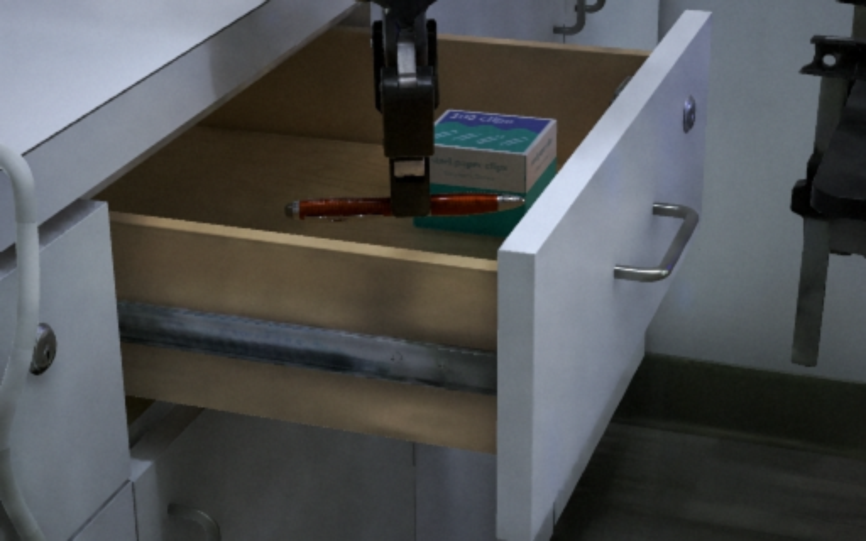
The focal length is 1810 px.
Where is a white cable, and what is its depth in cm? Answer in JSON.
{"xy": [19, 352], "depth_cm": 78.5}
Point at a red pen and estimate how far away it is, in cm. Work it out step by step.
Pixel: (359, 212)
Opposite edges: (284, 211), (390, 209)
Size in pixels = √((390 - 284)² + (211 - 209)²) = 106 px
Physical size ≈ 6.0 cm
Depth = focal length · physical size / size in pixels = 1810 · 6.0 / 106 = 102.5 cm
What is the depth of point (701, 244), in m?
2.28
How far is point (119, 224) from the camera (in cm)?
94.7
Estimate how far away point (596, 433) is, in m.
2.11
